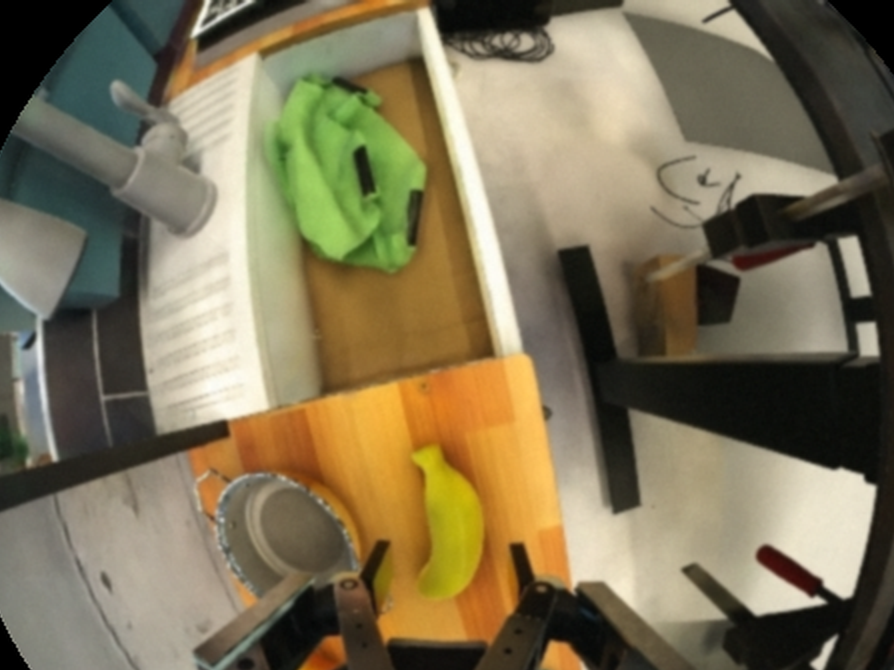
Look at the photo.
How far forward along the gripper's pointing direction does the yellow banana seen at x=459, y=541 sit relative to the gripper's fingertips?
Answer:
0.6 cm
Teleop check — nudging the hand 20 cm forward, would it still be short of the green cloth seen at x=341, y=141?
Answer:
no
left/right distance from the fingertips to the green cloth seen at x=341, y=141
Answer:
left by 10.8 cm
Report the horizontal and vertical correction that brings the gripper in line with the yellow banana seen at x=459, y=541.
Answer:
right by 0.4 cm; up by 0.7 cm
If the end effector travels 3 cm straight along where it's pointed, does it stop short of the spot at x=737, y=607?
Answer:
no
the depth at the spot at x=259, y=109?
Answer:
21.0 cm
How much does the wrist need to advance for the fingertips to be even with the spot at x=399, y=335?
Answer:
12.5 cm
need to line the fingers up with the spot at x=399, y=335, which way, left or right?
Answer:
left
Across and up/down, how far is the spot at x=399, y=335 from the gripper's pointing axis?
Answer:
left by 4.7 cm; up by 11.9 cm
